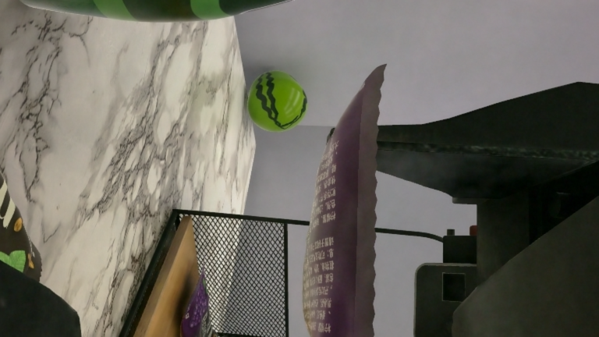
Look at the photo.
**Question:** With the gripper opened to 40 millimeters, will the green watermelon ball fit between the fingers?
1: No
2: Yes
**Answer:** 1

**Question:** what is distance of the green watermelon ball to the camera
1: 761 millimeters
2: 276 millimeters
3: 543 millimeters
4: 387 millimeters
**Answer:** 1

**Question:** Let me check the distance from the shelf at (182, 271) to the green watermelon ball at (274, 108).
1: 331 millimeters
2: 578 millimeters
3: 1764 millimeters
4: 1010 millimeters
**Answer:** 1

